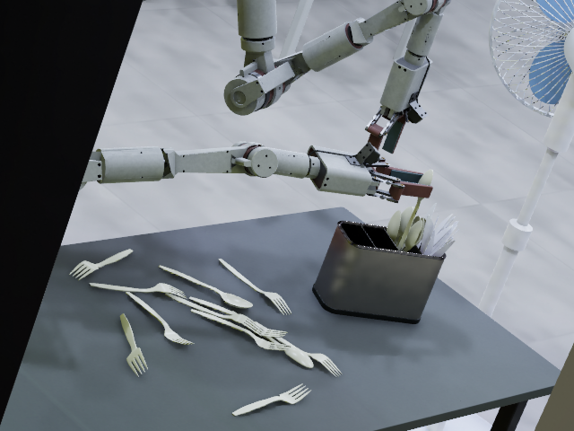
1. Where along the depth axis is the metal cutlery holder at <391, 282>, counting from the camera?
~4.05 m.
2. What's the camera depth reading for point <107, 376>?
~3.63 m.
3. The white plastic fork at <157, 288> — depth?
~3.90 m.
4. Is point <159, 325> at less than 2.3 m from the camera?
No.
5. Where along the depth axis is point <402, 94>, counting from the camera?
~4.16 m.
6. Checking: how far is point <347, 277> from my camera right now?
~4.02 m.
7. Could you estimate how far point <500, 384> is from the camera?
~4.03 m.
